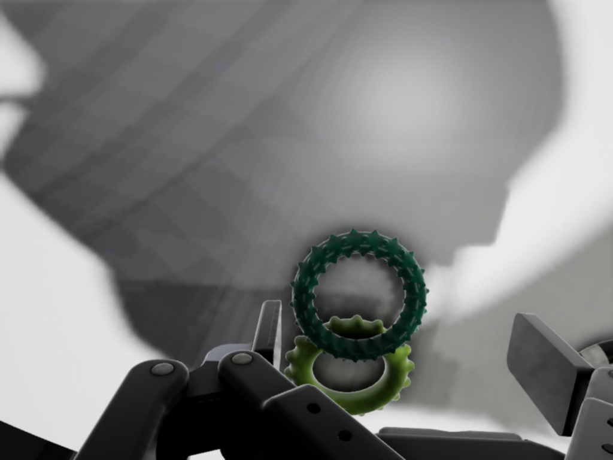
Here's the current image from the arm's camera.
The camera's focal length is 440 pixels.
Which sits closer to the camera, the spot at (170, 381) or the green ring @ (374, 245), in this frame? the spot at (170, 381)
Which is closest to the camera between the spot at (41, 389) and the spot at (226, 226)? the spot at (226, 226)
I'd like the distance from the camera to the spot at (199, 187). 192 mm
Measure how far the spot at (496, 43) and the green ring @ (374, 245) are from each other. 91 mm
